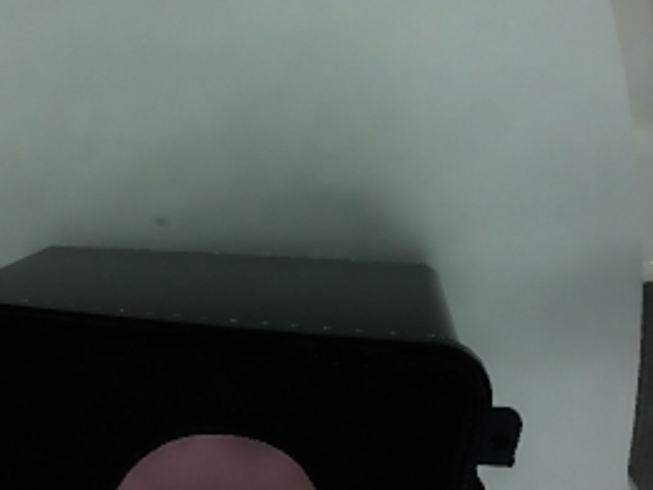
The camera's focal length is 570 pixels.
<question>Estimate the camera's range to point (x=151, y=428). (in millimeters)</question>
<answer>284 mm.</answer>
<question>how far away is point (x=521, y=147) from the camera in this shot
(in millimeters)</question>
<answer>225 mm.</answer>
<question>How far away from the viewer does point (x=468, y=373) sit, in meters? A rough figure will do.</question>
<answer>0.15 m.</answer>
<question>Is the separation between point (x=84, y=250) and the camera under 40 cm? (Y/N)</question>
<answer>Y.</answer>
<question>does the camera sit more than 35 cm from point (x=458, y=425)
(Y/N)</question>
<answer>N.</answer>
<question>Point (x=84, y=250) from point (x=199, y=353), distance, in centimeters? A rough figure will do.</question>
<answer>8 cm.</answer>
